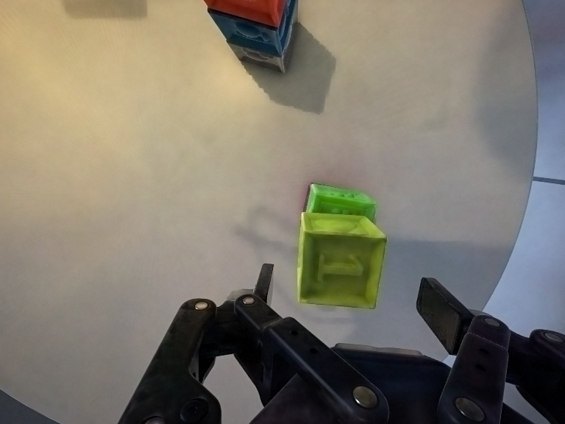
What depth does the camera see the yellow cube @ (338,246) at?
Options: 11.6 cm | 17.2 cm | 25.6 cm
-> 17.2 cm
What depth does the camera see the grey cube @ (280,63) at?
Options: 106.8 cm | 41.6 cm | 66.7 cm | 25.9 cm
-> 25.9 cm
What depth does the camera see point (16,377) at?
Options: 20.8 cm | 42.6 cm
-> 42.6 cm
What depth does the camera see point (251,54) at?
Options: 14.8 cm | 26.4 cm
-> 26.4 cm
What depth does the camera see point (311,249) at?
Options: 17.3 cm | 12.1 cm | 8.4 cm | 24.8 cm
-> 17.3 cm
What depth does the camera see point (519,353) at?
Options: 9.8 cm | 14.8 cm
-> 9.8 cm
